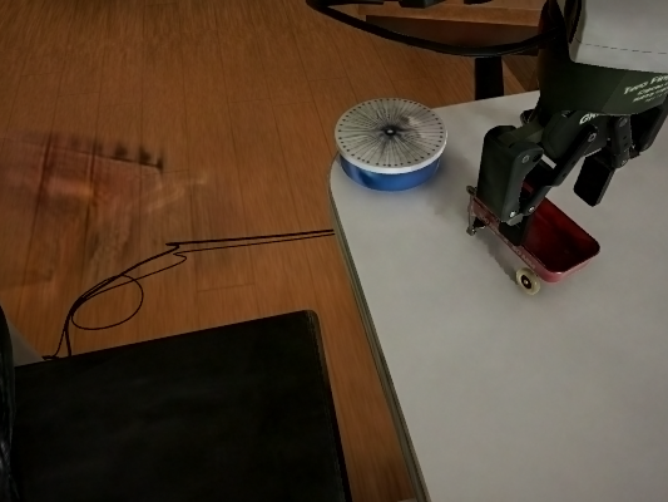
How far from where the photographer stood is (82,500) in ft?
1.825

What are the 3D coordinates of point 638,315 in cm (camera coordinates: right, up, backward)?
(22.7, -4.8, -42.0)

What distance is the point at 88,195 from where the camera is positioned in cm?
154.6

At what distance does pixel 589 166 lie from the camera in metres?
0.411

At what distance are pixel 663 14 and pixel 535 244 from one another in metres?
0.233

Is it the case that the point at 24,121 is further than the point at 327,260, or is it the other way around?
the point at 24,121

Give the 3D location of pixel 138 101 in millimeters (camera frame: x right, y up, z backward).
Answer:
(-629, 482, -1824)

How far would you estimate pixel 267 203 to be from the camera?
1.513m

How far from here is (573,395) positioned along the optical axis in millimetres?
381

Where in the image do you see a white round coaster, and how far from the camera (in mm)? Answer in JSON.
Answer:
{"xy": [411, 128], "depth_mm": 521}

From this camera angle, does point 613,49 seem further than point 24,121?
No

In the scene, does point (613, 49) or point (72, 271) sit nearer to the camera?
point (613, 49)

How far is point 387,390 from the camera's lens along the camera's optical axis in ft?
1.322

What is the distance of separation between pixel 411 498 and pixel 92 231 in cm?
101.2

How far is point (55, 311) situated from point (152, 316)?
22.5 centimetres

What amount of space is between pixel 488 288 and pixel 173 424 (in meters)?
0.367

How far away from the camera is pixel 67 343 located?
123.6 cm

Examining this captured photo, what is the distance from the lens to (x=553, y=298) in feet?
1.420
